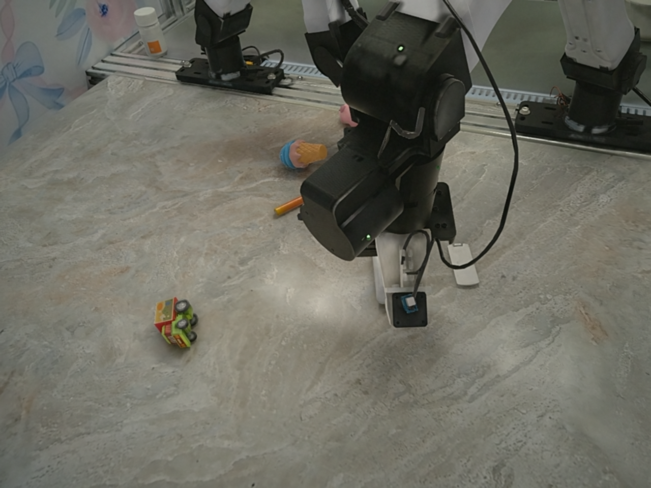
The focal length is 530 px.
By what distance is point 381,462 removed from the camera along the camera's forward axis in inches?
18.10

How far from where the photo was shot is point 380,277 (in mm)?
581

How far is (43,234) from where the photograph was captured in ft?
2.350

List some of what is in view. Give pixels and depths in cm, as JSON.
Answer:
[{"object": "white jar", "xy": [153, 44], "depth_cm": 105.8}]

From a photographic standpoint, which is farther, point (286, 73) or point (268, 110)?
point (286, 73)

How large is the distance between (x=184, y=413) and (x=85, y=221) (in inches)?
13.73

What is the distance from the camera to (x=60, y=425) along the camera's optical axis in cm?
51.0

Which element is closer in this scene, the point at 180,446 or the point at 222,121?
the point at 180,446

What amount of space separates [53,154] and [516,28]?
0.873 m

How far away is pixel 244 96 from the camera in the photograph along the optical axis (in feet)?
3.084

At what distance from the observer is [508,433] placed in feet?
1.537

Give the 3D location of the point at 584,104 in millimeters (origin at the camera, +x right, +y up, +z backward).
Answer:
(355, 191, -731)

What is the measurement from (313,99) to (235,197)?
27.4 centimetres

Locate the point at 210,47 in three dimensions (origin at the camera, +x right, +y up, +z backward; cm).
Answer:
(-19.4, 33.4, -90.4)

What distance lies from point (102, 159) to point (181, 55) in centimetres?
35.2

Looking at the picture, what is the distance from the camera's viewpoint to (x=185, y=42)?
1122 millimetres

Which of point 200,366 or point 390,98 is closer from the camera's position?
point 390,98

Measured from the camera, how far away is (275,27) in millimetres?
1138
